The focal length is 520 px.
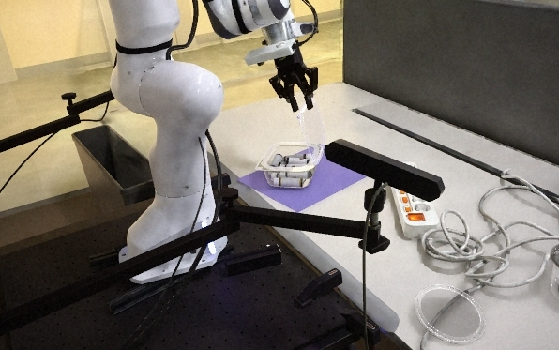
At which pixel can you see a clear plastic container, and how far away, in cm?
(311, 129), 136.0 cm

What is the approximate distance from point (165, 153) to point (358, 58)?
1315 millimetres

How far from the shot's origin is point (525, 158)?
146.6 cm

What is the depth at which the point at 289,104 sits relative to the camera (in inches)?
78.98

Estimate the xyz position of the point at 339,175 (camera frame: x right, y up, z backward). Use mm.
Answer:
(165, -3, -1452)

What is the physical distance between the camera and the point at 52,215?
9.283 feet

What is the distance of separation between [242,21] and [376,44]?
899 millimetres

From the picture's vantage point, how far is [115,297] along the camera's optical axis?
959mm

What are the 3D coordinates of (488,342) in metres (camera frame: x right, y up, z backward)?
(0.352, -0.283, -0.884)

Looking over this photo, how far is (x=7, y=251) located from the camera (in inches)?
47.60

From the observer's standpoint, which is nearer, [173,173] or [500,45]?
[173,173]

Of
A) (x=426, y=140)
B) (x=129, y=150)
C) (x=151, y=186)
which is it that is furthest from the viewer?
(x=129, y=150)

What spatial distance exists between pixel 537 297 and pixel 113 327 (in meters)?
0.772

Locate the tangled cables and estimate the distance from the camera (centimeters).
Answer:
(445,256), 104.0 centimeters

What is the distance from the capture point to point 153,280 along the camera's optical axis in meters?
0.989

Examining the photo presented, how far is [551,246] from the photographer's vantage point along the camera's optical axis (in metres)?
1.107

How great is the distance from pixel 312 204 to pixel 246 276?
14.24 inches

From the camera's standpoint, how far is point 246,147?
1.673 meters

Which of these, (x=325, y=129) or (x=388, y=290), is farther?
(x=325, y=129)
